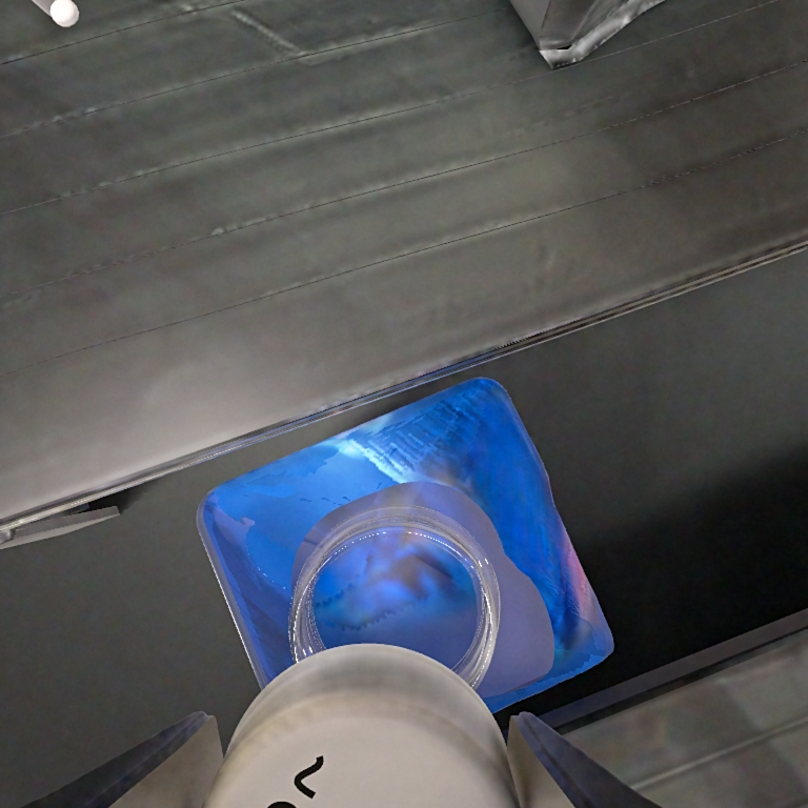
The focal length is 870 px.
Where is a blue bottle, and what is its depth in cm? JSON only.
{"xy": [410, 534], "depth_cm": 14.2}
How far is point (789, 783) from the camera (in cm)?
17.1
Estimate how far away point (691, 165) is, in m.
0.180
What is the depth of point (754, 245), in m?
0.180
